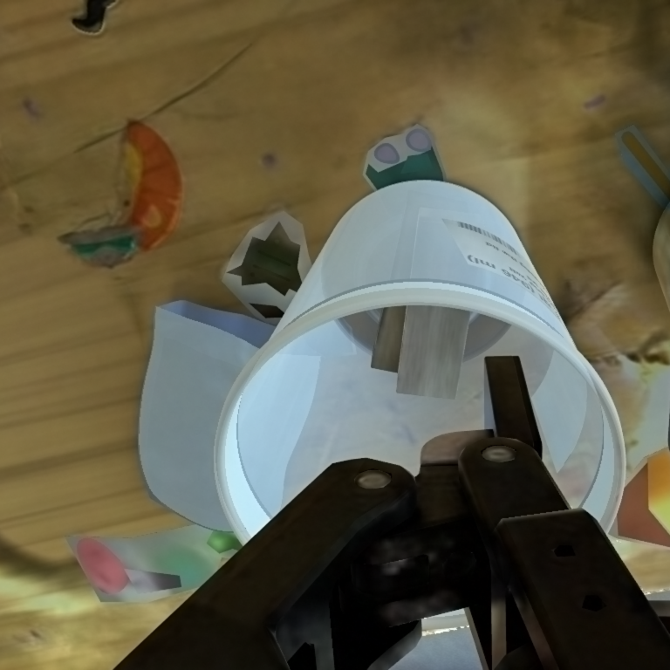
Centering the claw on the spot at (652, 153) means moving it 5.4 cm right and 2.0 cm up.
To touch the spot at (156, 542), the robot must shift its gripper 16.9 cm left, 18.0 cm down and 20.7 cm forward.
Aligning the TCP with the wooden block at (445, 345) requires a shift to the left.
In camera coordinates, the wooden block at (445, 345) has a depth of 33.5 cm.
The gap from the gripper tips to the spot at (281, 214) is around 20.7 cm.
